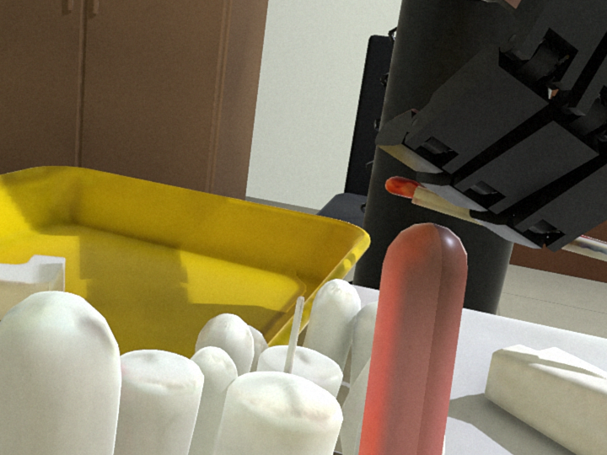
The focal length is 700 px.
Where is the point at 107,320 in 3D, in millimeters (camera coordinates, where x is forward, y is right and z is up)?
(413, -118, -56)

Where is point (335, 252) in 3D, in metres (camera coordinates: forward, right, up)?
(0.533, 0.024, -0.019)

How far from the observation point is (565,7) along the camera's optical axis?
278 millimetres

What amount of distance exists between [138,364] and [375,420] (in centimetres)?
11.5

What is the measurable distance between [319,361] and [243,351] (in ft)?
0.10

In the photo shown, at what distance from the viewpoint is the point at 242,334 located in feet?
0.58

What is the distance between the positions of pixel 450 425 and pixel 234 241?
9.91 inches

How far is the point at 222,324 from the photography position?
0.17m

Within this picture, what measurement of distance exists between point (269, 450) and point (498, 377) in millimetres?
313

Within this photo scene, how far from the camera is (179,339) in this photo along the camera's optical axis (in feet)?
1.32

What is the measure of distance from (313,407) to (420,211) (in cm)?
64.8

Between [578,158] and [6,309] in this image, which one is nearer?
[578,158]

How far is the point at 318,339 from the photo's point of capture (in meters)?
0.20

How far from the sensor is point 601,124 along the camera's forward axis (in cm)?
29.8

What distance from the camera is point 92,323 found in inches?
3.53

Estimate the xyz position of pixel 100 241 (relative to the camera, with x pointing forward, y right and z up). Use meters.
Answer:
(0.554, -0.163, -0.011)

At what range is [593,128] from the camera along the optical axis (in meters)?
0.30

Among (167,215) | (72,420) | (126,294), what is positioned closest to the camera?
(72,420)

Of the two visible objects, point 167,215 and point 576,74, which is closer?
point 576,74

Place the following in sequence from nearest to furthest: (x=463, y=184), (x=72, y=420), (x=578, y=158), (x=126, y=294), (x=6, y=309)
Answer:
(x=72, y=420), (x=578, y=158), (x=463, y=184), (x=6, y=309), (x=126, y=294)

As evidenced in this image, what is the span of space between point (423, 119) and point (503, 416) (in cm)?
16.9

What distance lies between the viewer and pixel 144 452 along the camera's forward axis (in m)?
0.13

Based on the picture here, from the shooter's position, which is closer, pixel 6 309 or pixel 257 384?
pixel 257 384
